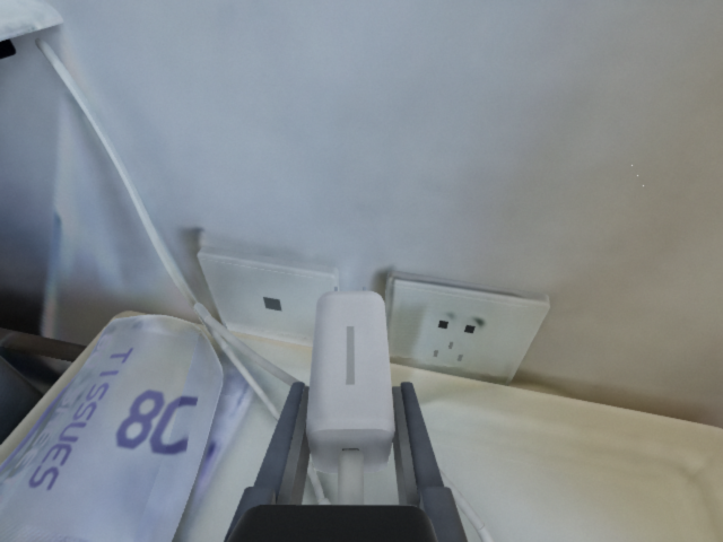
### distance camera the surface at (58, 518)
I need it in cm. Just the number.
15.3

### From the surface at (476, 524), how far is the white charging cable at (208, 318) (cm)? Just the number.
13.5

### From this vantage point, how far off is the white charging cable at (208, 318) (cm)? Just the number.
17.5

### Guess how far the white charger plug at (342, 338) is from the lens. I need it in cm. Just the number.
12.9

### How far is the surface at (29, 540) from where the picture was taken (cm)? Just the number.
15.0

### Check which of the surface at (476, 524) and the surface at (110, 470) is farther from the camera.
surface at (110, 470)

